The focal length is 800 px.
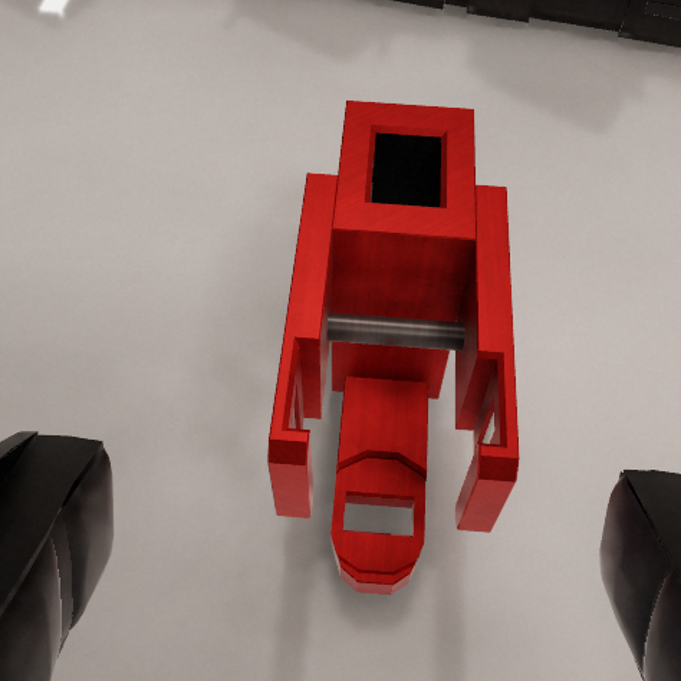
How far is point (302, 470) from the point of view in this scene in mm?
138

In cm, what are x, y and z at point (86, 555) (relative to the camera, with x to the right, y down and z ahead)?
(-3.3, 2.8, 10.7)

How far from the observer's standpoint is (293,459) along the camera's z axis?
13.6 cm

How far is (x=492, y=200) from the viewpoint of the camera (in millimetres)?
164

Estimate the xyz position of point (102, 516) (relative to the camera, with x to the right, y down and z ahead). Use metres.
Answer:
(-0.033, 0.024, 0.113)

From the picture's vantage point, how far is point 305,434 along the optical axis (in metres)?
0.136

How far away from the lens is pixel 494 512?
0.485 ft

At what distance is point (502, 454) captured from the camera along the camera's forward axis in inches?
5.29

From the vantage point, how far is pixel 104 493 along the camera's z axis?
4.47 inches

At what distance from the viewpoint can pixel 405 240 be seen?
16.0 cm

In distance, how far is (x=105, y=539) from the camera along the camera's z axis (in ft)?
0.377
